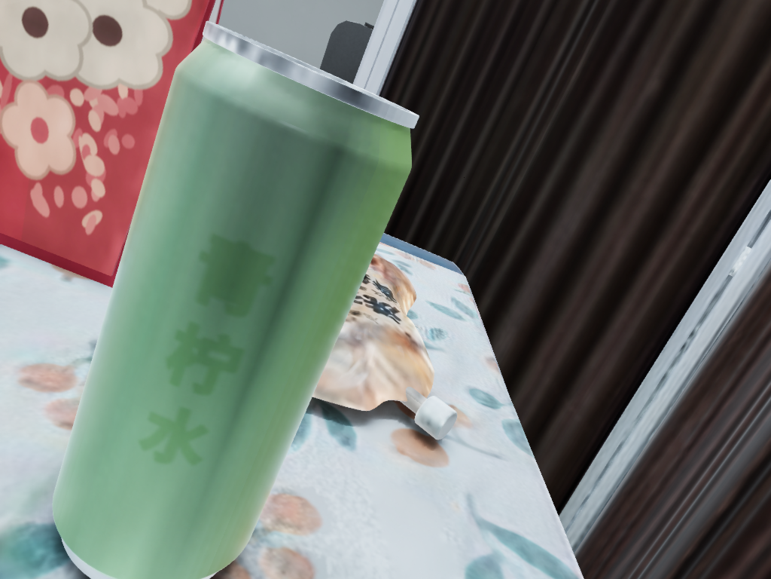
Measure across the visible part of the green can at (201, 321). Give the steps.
Real span ≈ 5.1 cm
Edge pixels: (113, 283), (322, 374)
Apparent span = √((322 − 113)² + (374 − 283)²) = 228 px
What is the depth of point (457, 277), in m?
0.569
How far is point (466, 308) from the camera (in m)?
0.490
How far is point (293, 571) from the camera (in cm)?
17.3
